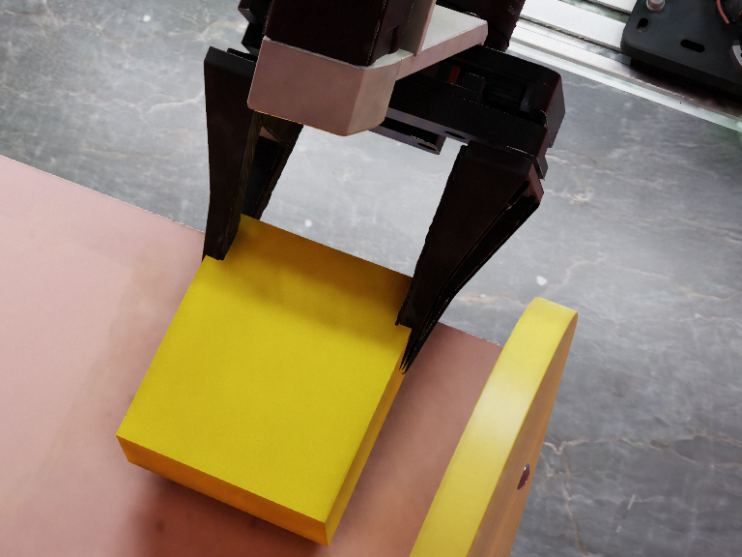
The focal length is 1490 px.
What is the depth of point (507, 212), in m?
0.48
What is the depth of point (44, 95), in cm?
102.3
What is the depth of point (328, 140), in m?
0.99
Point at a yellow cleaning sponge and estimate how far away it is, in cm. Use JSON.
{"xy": [234, 399], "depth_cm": 45.7}
